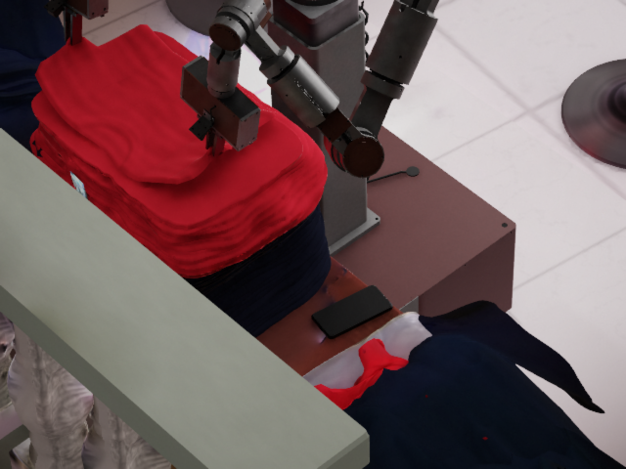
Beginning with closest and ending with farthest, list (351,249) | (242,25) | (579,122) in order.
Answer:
(242,25), (351,249), (579,122)

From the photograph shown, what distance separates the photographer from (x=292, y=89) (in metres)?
4.008

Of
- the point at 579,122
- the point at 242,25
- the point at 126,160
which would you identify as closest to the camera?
the point at 242,25

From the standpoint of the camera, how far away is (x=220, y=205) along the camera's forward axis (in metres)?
4.221

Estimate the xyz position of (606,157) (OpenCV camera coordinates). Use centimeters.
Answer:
(67.9, -17.7, 560.1)

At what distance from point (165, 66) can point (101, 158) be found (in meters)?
0.253

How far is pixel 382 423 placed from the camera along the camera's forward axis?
407.4 cm

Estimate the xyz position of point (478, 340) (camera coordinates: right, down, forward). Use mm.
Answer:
(293, 187, 4284)

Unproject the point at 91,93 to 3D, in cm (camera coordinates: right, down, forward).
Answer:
(-40.1, -25.6, 439.5)

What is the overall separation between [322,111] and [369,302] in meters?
0.519

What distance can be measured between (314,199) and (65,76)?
508mm

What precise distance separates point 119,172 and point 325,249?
43.6 centimetres

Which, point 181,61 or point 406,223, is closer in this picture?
point 181,61

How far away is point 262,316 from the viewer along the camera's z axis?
14.380ft

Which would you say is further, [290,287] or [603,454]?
[290,287]

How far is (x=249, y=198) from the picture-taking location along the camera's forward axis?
4.246 metres

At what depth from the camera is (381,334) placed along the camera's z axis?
171.89 inches

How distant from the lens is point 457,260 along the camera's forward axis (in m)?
4.977

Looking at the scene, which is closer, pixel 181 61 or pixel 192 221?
pixel 192 221

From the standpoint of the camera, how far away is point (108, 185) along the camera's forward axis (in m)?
4.293

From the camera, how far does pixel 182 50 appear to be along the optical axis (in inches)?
177.16

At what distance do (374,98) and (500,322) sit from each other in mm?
497

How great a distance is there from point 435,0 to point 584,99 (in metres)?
1.686
